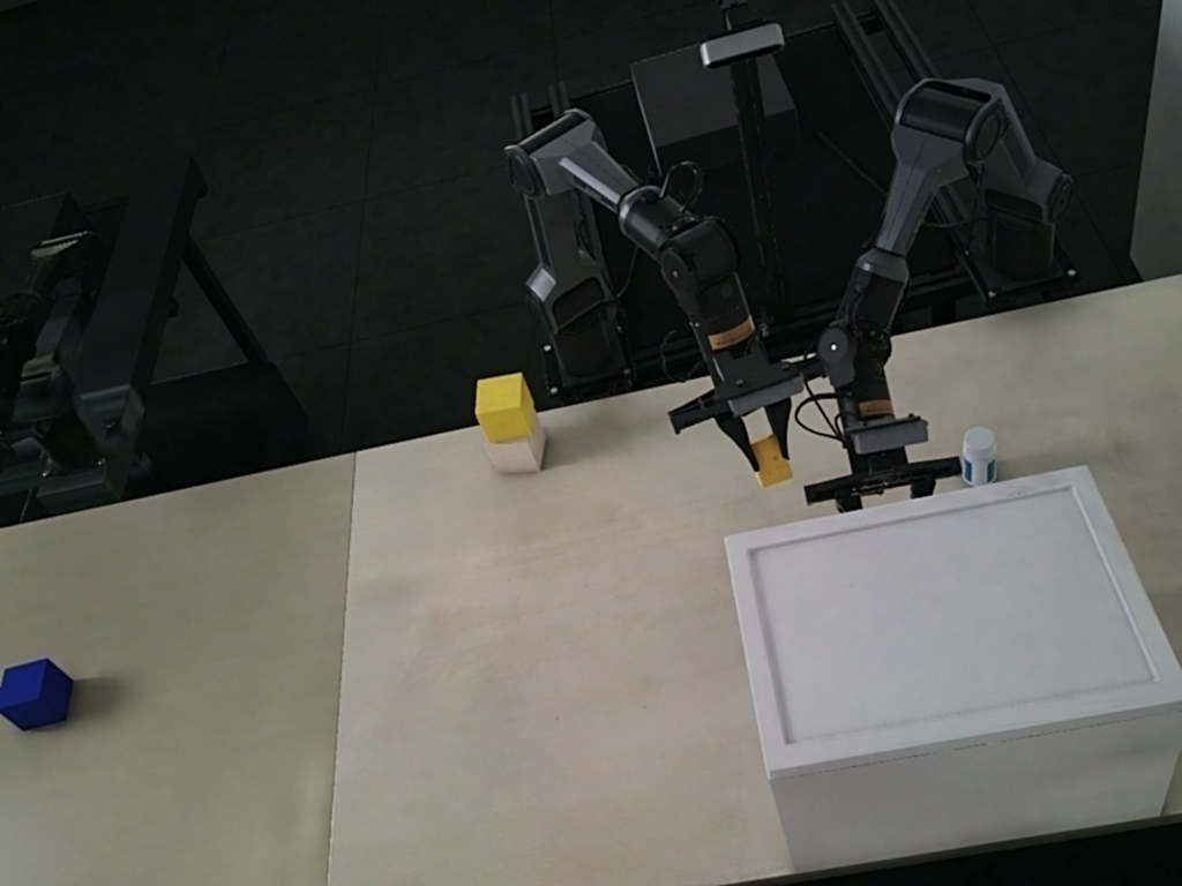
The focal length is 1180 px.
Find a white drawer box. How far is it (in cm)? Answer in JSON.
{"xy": [913, 614], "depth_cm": 105.4}
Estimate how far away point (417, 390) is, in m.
2.849
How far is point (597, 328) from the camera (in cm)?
156.8
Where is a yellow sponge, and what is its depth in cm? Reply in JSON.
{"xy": [777, 468], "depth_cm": 122.3}
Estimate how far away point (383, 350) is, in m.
2.974
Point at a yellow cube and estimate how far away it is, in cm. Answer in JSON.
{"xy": [493, 407], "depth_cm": 150.7}
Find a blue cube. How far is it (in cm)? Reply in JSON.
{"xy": [28, 706], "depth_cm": 146.4}
